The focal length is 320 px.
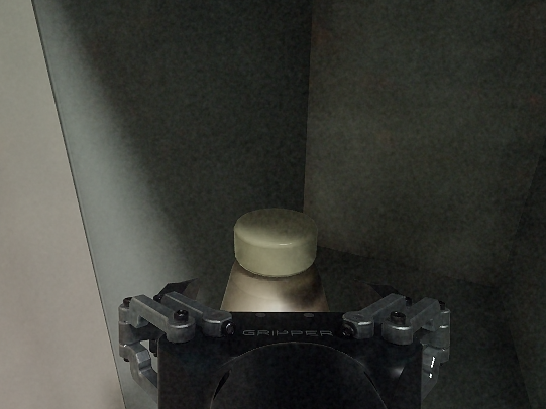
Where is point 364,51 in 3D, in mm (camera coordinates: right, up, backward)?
(161, 270, -563)

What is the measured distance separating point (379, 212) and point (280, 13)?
0.408 m

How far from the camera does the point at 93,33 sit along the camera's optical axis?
0.215 meters

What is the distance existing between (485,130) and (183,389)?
1.956ft

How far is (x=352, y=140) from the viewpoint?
62.7 cm

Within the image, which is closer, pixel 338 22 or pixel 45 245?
pixel 45 245

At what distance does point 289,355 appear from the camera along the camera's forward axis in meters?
0.083

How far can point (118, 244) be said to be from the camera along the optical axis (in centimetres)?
27.1

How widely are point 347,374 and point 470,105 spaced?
0.576m

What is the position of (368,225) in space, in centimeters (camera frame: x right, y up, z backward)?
(19.7, -4.1, -67.6)

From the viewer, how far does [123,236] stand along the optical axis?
0.899ft

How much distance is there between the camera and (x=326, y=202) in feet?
2.292

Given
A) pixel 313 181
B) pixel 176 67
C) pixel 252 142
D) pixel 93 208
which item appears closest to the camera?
pixel 93 208

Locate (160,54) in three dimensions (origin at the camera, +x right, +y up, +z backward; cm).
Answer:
(-9.9, 13.3, -27.4)

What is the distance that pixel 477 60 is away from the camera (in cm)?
50.4

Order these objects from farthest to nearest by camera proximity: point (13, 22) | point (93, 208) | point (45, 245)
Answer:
point (93, 208) → point (45, 245) → point (13, 22)

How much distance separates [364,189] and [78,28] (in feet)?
1.816

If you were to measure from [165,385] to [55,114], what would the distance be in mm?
164

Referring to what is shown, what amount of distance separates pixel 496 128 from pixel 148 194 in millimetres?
537

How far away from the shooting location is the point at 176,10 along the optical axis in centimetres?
28.0

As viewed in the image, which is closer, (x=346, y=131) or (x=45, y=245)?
(x=45, y=245)

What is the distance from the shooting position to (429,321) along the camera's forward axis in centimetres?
13.9
